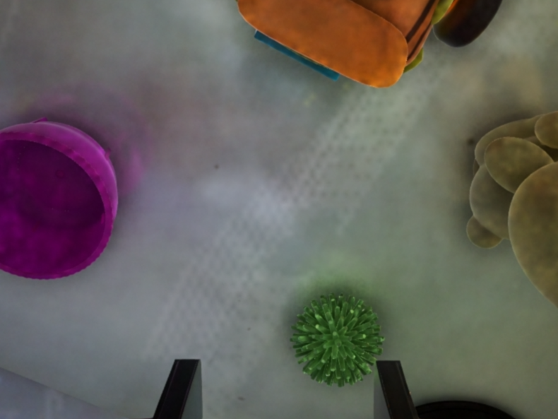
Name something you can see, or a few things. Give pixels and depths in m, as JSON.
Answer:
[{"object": "green spiky ball", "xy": [341, 347], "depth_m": 0.255}, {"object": "purple container", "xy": [65, 246], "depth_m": 0.254}]

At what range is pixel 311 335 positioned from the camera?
0.854 feet

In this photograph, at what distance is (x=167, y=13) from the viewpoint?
22.7 centimetres

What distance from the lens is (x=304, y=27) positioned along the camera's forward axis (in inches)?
6.50

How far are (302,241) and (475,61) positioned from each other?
0.101 m

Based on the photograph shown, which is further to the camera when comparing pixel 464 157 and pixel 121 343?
pixel 121 343

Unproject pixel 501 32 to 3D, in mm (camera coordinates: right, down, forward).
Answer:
(82, -65, 226)

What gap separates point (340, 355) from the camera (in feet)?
0.836

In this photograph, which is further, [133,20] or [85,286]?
[85,286]

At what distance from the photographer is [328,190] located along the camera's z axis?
0.845 ft

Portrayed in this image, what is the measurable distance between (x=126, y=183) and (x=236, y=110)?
5.6 cm

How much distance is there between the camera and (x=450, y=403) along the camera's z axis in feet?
1.000

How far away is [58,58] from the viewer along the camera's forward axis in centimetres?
23.5

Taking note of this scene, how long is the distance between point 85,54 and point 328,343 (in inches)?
5.76

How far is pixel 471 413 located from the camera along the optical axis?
0.304 meters

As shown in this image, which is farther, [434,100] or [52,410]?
[52,410]

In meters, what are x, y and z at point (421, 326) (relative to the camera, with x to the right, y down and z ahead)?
(0.066, 0.054, 0.288)

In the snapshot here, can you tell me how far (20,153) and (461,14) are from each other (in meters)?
0.175
